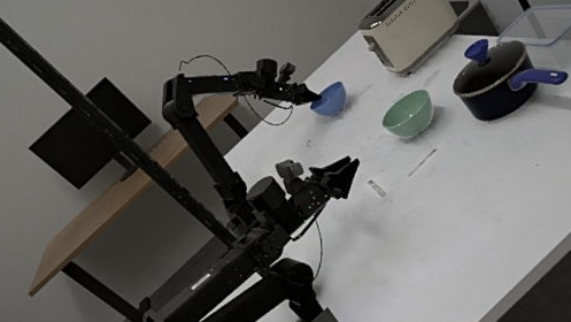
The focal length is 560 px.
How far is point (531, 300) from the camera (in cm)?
176.6
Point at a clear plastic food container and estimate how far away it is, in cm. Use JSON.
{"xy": [548, 58], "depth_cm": 110.4}
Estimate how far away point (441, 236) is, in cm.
99.0
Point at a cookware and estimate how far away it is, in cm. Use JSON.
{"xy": [507, 54], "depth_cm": 109.8}
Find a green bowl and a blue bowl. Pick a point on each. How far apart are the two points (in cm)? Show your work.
Green bowl: at (404, 110), depth ≈ 136.2 cm
Blue bowl: at (333, 98), depth ≈ 168.5 cm
Difference in the image plane ≈ 21.7 cm
Depth difference = 168.5 - 136.2 = 32.3 cm
Distance = √(difference in the image plane² + depth difference²) = √(21.7² + 32.3²) = 38.9 cm
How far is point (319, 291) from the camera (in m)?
1.118
